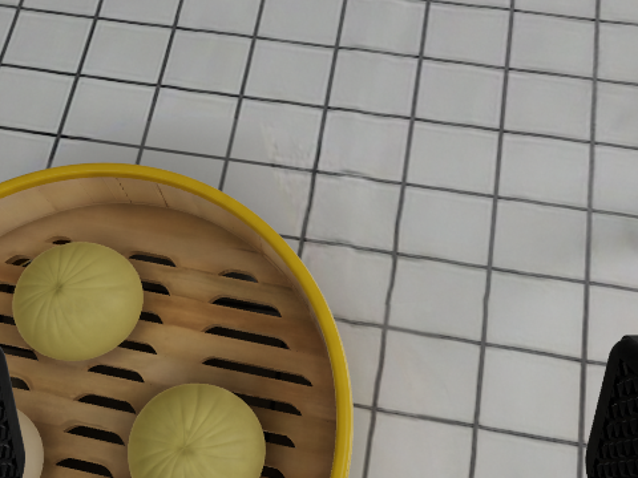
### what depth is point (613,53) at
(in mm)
416

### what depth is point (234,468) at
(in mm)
282

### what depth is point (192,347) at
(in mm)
330

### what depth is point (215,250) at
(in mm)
346

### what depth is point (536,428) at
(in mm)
345

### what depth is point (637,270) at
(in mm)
371

